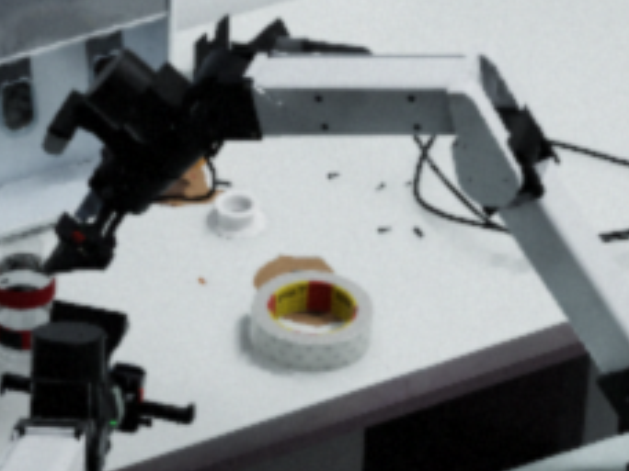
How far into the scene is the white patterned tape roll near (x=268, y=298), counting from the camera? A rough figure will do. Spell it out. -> Fourteen feet.
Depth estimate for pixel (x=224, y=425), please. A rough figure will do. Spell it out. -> Thirteen feet.
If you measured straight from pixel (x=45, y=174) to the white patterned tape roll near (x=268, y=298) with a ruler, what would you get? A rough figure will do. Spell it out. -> One foot.
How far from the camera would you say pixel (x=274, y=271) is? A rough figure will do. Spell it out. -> Fourteen feet.
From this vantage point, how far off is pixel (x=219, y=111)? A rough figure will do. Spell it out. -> Thirteen feet.
